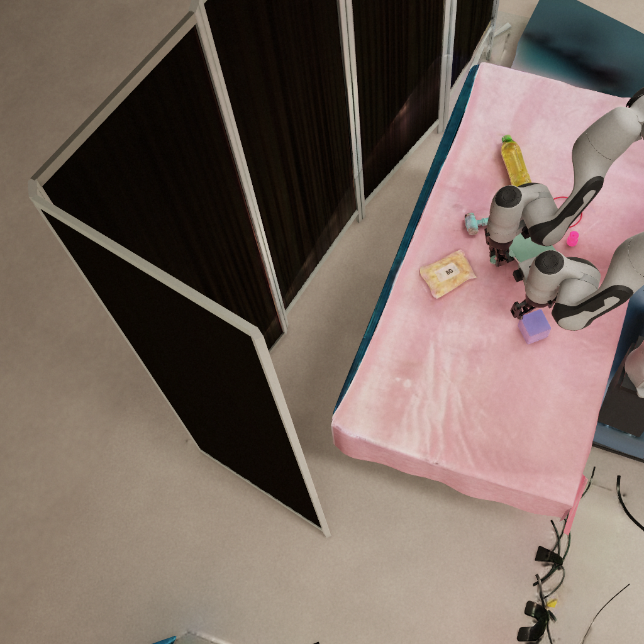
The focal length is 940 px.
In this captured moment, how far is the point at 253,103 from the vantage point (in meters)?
2.56

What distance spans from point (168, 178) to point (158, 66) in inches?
13.67

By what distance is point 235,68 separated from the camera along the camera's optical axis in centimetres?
239.4

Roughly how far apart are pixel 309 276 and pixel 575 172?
1394mm

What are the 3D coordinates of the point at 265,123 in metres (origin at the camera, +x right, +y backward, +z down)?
(-0.162, -2.684, -0.566)

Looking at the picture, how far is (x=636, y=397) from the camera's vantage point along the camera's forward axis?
2.74 m

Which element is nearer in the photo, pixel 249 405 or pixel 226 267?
pixel 249 405

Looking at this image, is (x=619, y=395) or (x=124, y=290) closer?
(x=124, y=290)

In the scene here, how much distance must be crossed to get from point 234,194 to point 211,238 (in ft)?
0.47

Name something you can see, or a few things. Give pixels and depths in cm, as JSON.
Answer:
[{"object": "bottle", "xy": [515, 161], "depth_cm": 297.2}, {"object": "folding screen", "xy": [175, 163], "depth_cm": 234.0}, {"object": "yellow food bag", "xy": [445, 272], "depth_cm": 286.7}]

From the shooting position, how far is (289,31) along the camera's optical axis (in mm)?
2545

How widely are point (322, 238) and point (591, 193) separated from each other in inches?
51.51

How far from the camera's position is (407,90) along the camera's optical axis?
3475 mm

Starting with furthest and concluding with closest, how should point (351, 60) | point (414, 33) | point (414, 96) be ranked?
point (414, 96), point (414, 33), point (351, 60)

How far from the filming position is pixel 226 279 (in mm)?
2956

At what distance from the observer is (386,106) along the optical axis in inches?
134.29

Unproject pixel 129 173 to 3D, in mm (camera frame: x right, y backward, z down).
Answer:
(-450, -2200, -348)

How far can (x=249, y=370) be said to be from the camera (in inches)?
79.13
